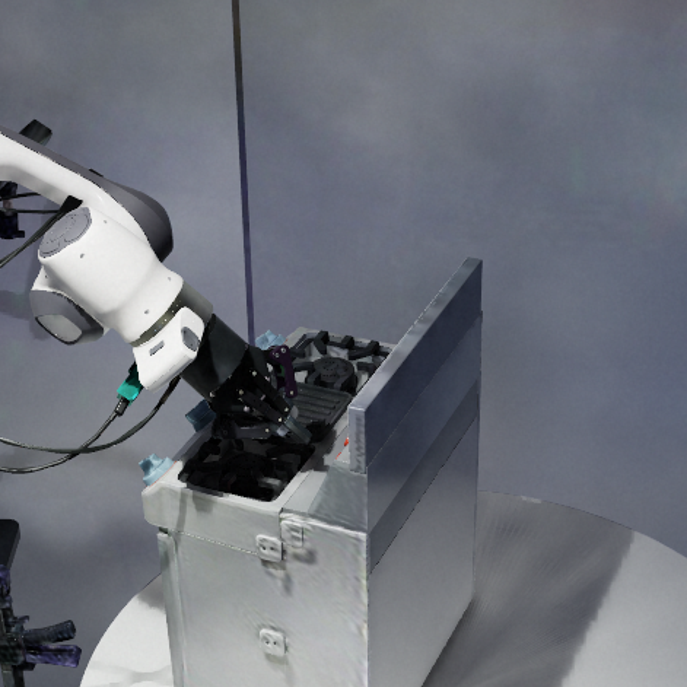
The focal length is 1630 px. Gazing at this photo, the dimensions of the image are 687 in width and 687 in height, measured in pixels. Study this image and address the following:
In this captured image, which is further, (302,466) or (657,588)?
(657,588)

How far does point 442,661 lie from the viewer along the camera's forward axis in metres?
2.091

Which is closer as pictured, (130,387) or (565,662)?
(130,387)

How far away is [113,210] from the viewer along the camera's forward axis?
69.33 inches

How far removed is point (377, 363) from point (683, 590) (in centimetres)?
53.8

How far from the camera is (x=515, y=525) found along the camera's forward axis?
91.93 inches

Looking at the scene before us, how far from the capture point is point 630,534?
2.314m

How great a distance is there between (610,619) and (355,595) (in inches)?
20.33

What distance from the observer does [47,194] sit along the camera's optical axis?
70.33 inches

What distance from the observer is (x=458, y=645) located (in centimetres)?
211.7

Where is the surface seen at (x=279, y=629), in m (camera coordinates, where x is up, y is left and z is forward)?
(-0.324, 0.073, 1.845)

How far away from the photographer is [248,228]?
2.573 metres

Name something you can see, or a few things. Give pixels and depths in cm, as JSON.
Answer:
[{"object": "grey stove", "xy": [352, 538], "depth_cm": 174.0}]

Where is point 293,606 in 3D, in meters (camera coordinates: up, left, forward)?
(-0.294, 0.055, 1.819)

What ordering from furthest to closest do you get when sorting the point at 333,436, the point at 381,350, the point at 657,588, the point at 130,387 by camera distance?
the point at 657,588 > the point at 381,350 > the point at 333,436 > the point at 130,387

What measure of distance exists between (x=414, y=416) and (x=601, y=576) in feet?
1.846

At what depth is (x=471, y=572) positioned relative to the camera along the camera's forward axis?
2.162 metres

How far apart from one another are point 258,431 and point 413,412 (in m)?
0.174
